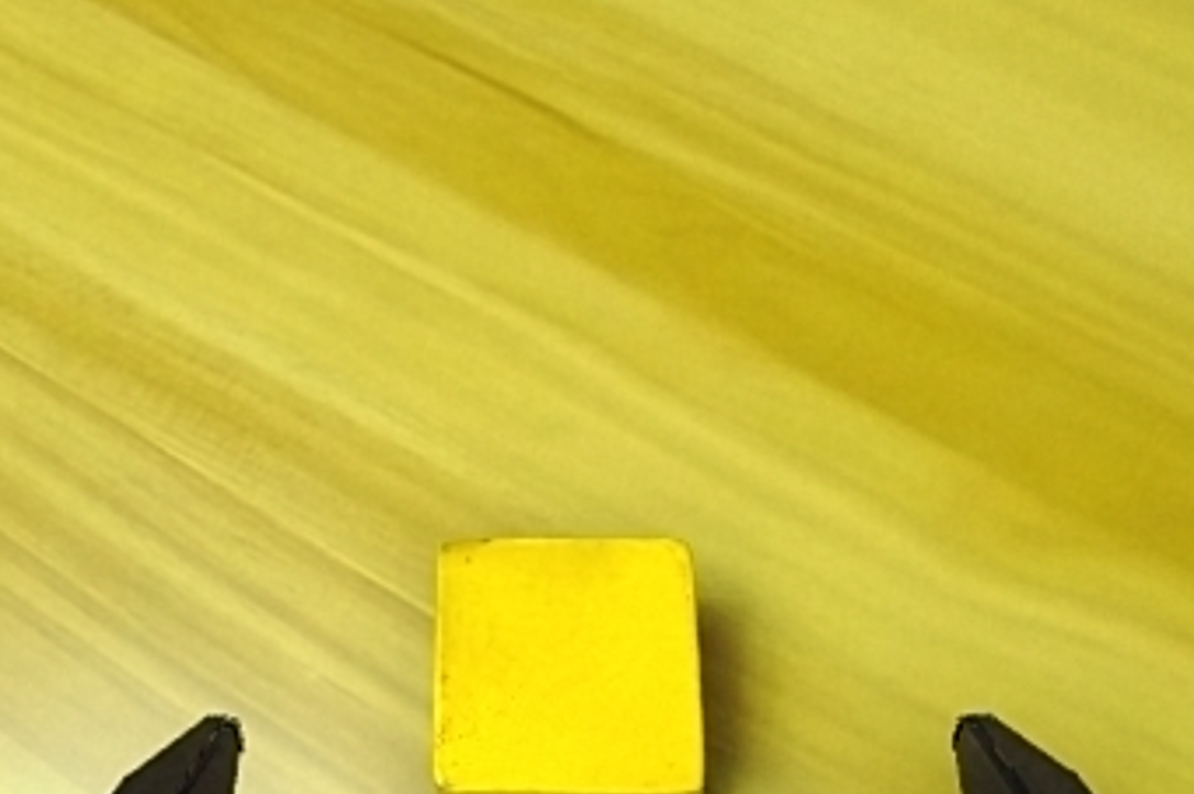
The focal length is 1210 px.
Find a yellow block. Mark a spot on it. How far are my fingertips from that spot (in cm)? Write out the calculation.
Where the fingertips would meet: pixel (586, 752), depth ≈ 14.1 cm
Yellow block: pixel (512, 715), depth ≈ 17.2 cm
Ahead = object depth - fingertip depth = 17.2 - 14.1 = 3.1 cm
Right of the fingertips ≈ -1.0 cm
Down from the fingertips ≈ 0.2 cm
Straight-line distance = sqrt(ahead^2 + right^2 + down^2) = sqrt(3.1^2 + (-1.0)^2 + 0.2^2) = 3.3 cm
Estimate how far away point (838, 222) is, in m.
0.252
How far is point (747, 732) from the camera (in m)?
0.211
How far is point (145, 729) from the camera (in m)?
0.212
